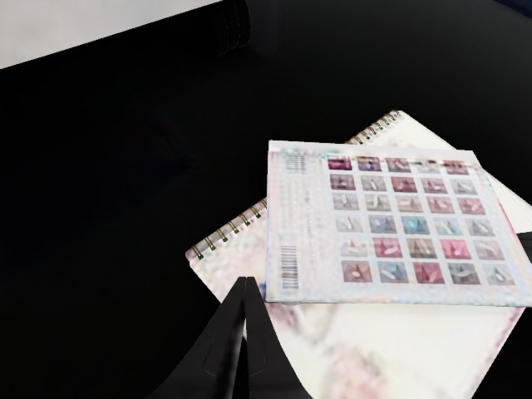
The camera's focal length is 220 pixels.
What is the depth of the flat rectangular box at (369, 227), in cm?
13.0
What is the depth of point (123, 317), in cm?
12.3
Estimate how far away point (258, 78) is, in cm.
21.6
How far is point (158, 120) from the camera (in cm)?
18.6
